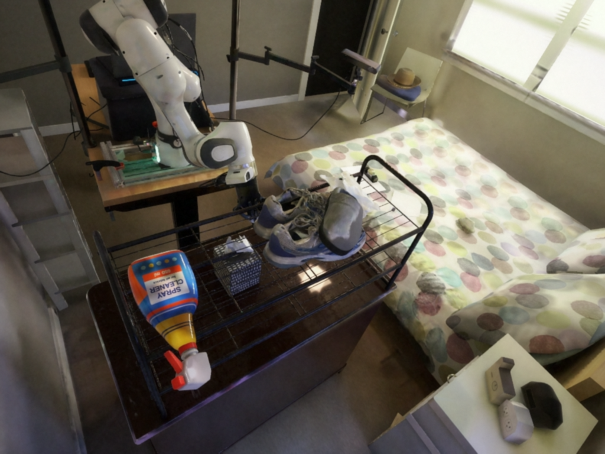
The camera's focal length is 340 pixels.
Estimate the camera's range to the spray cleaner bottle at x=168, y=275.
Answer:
The camera is 678 mm from the spray cleaner bottle at x=168, y=275.
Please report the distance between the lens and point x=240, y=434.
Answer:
1379 mm.
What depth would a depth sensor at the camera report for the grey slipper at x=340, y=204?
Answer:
805 mm, roughly.
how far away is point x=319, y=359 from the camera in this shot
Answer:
Approximately 1322 mm.
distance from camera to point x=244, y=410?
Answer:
About 1182 mm from the camera.
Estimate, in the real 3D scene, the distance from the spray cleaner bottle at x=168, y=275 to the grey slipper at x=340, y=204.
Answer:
About 406 mm.
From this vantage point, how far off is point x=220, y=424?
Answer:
About 1118 mm from the camera.
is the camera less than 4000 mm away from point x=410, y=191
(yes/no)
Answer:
Yes.
